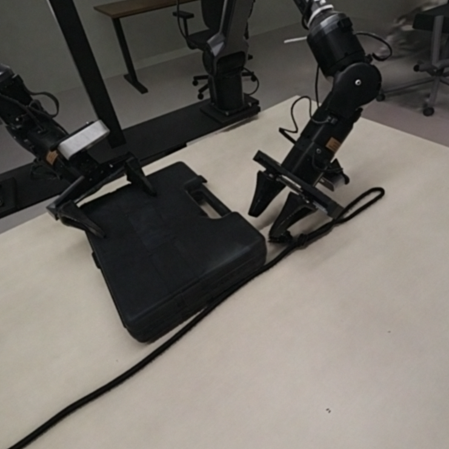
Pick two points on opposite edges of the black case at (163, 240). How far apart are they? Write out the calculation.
True size ≈ 21.6 cm
Opposite edges: (104, 280), (222, 202)
Size in the image = √((222 - 104)² + (280 - 202)²) = 141 px
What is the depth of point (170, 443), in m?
0.308
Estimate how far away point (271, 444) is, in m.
0.298
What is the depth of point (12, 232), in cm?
57.8
